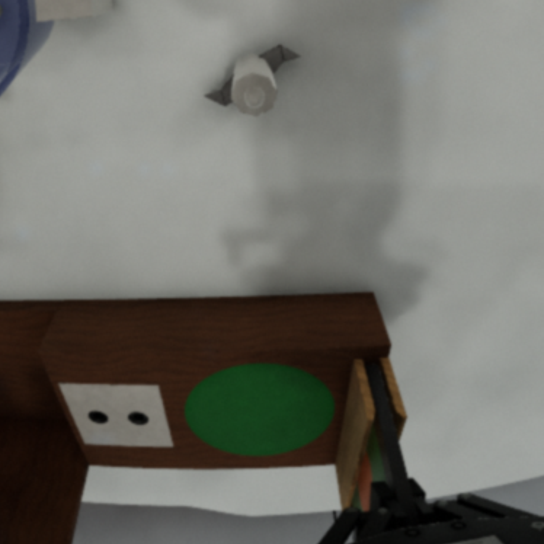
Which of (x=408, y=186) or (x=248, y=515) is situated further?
(x=248, y=515)

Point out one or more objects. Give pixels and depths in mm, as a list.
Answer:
- blade [258,73]: 147 mm

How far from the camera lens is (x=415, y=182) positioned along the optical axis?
215 mm

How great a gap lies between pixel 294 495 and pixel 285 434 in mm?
150

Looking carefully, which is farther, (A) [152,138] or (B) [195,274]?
(B) [195,274]

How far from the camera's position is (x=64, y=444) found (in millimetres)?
270

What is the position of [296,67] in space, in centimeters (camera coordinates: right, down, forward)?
(1.0, -8.2, 18.3)

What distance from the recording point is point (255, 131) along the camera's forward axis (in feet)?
0.649

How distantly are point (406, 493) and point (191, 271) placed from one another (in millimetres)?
142

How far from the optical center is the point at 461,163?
0.689 ft

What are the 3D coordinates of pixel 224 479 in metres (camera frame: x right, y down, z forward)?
(-0.035, 0.158, 0.347)

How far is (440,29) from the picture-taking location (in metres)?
0.175

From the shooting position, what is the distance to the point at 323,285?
24.6 cm

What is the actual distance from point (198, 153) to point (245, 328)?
0.082 m

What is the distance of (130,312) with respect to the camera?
0.234 meters

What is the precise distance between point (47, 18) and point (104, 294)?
146 millimetres

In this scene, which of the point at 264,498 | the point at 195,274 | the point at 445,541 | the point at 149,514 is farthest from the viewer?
the point at 149,514

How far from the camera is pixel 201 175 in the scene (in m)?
0.208
